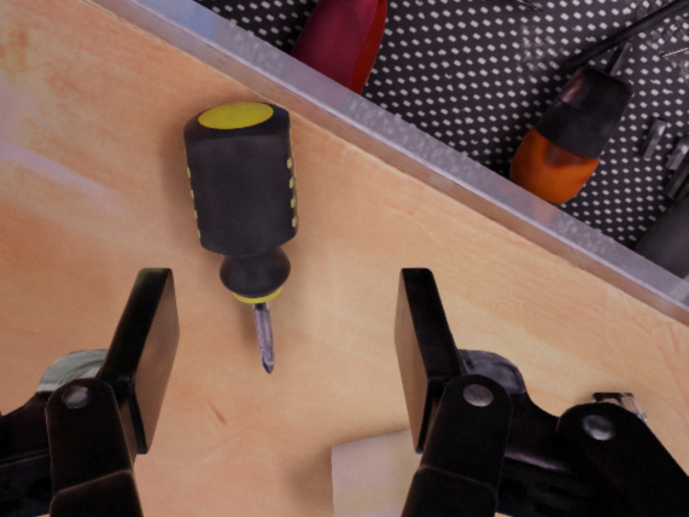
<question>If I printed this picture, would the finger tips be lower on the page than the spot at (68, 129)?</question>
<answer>Yes.</answer>
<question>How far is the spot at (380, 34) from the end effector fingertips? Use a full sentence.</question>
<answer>The spot at (380, 34) sits 16.6 cm from the gripper's fingertips.</answer>
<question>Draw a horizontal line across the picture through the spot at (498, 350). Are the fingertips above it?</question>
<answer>Yes.</answer>
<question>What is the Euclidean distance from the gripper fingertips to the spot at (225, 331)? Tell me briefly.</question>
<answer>Distance from the fingertips to the spot at (225, 331): 9.1 cm.</answer>
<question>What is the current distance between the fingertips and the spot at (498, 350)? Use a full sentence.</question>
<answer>The spot at (498, 350) sits 12.3 cm from the gripper's fingertips.</answer>
